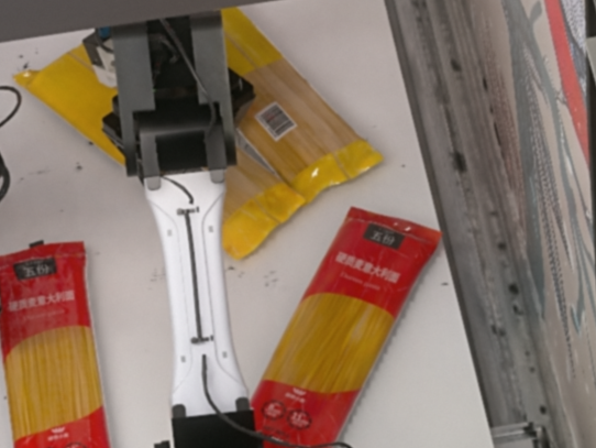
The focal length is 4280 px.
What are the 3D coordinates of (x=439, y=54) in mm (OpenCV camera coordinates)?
(132, -158, 3989)

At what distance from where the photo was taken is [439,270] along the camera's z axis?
3.746 metres

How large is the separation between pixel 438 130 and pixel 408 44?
0.372 ft

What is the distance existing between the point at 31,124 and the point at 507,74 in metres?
0.466

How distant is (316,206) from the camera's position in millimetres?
3806

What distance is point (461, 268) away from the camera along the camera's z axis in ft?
12.473

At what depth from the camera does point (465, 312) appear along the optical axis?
12.390 feet

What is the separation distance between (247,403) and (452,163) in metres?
0.532

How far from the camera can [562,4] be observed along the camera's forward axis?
126.95 inches

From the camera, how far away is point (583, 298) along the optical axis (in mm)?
3439

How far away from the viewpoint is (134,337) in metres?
3.715

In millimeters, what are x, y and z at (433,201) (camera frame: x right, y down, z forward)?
(123, -20, 3867)

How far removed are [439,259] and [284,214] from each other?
0.146m

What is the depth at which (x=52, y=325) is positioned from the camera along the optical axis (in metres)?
3.694

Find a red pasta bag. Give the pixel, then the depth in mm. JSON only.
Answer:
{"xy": [69, 440], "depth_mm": 3601}
